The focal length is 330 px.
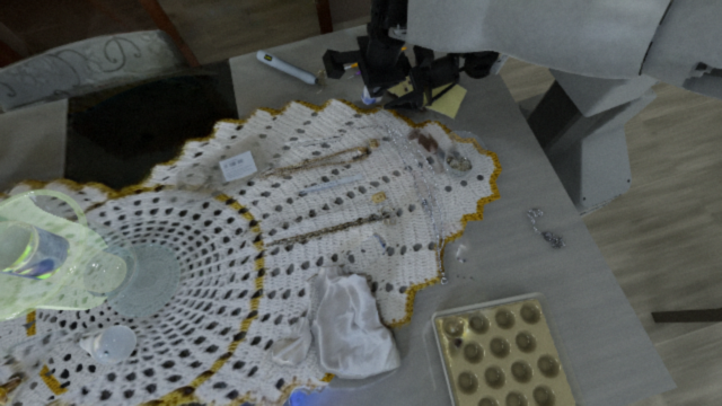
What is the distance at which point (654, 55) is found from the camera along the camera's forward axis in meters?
0.291

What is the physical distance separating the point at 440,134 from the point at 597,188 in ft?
2.526

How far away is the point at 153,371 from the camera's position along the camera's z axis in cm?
59.8

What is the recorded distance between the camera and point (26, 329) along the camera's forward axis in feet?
2.078

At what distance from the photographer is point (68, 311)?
0.642 meters

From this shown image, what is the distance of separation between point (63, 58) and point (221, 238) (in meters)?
0.637

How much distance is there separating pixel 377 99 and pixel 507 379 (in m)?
0.583

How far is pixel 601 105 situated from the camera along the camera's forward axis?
0.761m

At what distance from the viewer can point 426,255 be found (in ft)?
2.135

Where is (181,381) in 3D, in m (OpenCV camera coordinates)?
(-0.321, 0.319, 0.590)

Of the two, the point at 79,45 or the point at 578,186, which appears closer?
the point at 79,45

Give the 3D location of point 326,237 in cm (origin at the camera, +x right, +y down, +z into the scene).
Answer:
(-7.0, 7.0, 67.2)

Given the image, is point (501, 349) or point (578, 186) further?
point (578, 186)

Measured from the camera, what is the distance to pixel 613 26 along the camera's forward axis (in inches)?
11.52

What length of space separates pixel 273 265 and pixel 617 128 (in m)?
1.206

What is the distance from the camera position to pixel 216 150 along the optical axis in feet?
2.481

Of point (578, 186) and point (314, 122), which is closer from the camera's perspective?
point (314, 122)
